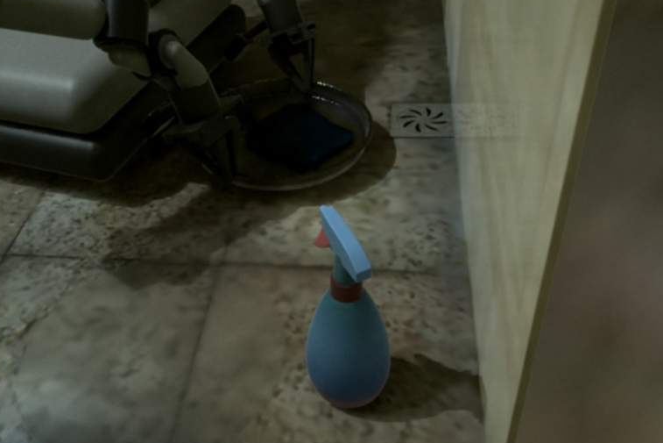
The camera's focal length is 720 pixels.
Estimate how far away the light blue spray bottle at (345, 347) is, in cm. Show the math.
Actual span ≈ 7.9 cm
Edges: (306, 347), (389, 347)
Apparent span = 389 − 306 = 83 px
Distance = focal length × actual span / apparent span = 720 × 7.9 / 83 = 68.5 cm
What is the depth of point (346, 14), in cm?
143.8
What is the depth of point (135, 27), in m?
0.824
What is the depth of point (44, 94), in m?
0.951
